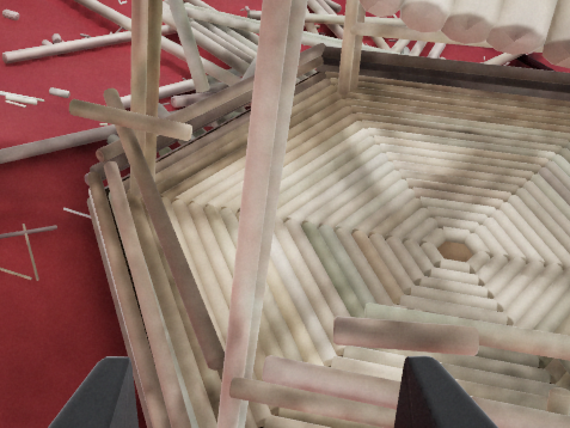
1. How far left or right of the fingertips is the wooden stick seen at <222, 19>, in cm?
left: 1.2 cm
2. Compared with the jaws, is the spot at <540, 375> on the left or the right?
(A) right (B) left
A
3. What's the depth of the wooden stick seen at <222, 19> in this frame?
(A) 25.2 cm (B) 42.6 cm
B
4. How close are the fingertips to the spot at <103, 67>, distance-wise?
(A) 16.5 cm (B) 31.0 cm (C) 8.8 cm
B
